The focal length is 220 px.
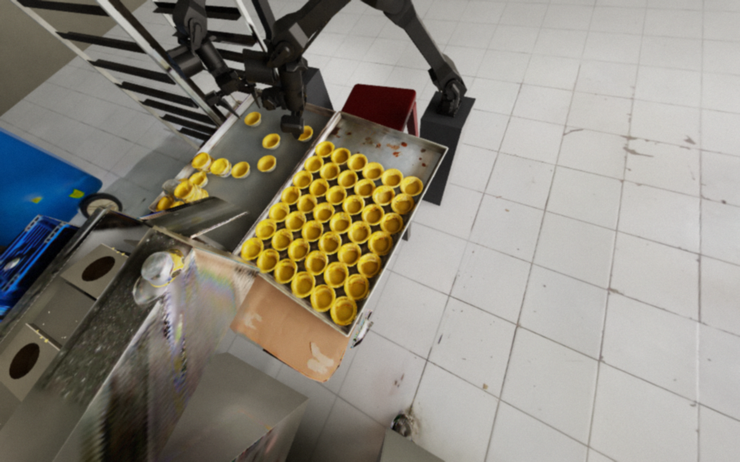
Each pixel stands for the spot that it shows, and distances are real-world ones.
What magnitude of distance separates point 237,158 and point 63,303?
0.558 m

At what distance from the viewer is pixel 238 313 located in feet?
1.879

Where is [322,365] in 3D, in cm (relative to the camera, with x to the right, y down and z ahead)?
(-10.9, 31.0, 51.1)

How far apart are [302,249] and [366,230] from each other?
187 mm

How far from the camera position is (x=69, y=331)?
0.389 meters

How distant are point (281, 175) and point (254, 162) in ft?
0.417

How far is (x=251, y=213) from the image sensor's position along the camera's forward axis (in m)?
0.697

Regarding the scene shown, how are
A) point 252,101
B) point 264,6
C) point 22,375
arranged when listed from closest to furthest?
point 22,375 → point 264,6 → point 252,101

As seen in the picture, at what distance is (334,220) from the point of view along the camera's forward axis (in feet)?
2.063

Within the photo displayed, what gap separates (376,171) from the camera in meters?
0.680

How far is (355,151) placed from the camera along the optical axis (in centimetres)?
72.1

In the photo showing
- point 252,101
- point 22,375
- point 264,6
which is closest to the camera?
point 22,375

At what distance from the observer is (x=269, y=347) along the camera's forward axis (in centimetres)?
53.9

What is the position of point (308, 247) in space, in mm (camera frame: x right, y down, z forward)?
(-167, 46, 600)

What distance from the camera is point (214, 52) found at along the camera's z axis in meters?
0.668

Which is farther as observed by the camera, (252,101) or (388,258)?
(252,101)

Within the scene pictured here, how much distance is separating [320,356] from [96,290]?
0.436m

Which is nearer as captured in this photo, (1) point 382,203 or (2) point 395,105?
(1) point 382,203

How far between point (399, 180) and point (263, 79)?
432mm

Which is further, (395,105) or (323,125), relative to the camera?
(395,105)

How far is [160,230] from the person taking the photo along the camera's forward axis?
1.366 ft

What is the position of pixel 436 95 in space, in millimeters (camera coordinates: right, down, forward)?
(235, -476, 781)

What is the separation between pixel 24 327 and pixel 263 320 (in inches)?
15.40
